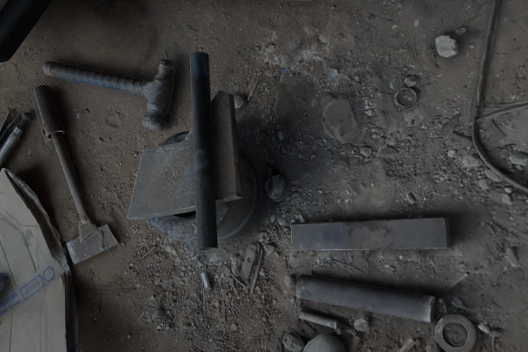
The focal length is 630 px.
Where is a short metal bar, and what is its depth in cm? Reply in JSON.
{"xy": [0, 283], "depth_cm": 113.5}
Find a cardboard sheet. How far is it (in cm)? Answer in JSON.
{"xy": [37, 316], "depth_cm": 108.3}
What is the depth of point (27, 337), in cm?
107.0
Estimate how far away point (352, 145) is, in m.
0.927
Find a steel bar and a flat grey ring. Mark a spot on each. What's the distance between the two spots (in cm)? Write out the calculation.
Steel bar: pixel (337, 236), depth ≈ 88.2 cm
Flat grey ring: pixel (456, 329), depth ≈ 81.2 cm
Offset in the image plane ≈ 18.0 cm
Depth offset = 88.2 - 81.2 = 7.0 cm
Distance = sqrt(offset in the image plane^2 + depth offset^2) = sqrt(18.0^2 + 7.0^2) = 19.3 cm
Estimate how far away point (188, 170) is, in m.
0.898
